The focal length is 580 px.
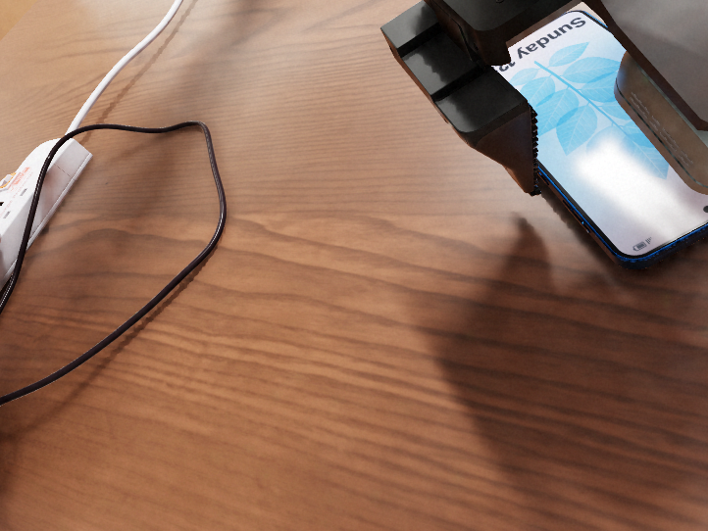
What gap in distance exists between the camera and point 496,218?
0.27 meters

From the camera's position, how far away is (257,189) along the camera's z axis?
363 mm

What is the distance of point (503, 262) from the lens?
252 millimetres

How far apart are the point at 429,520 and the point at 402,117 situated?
21.9 centimetres

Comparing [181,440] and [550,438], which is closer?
[550,438]

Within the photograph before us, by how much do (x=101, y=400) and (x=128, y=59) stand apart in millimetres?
347

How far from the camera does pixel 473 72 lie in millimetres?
183

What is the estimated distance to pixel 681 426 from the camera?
188 mm

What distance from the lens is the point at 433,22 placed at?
19.8 centimetres

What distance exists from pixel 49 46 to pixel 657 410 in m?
0.80

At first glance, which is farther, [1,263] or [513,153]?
[1,263]

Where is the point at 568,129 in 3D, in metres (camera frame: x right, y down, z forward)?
(0.100, -0.063, 0.262)

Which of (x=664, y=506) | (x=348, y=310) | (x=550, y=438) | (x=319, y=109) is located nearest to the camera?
(x=664, y=506)

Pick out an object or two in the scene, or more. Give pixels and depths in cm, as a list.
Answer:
- black charger cable [21, 259]: 43.5 cm

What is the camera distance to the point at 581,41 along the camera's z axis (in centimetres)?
29.1

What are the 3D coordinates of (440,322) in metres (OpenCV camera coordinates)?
(0.038, 0.024, 0.250)

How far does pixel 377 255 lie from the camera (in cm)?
28.8

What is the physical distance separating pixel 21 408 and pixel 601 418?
32.2 cm
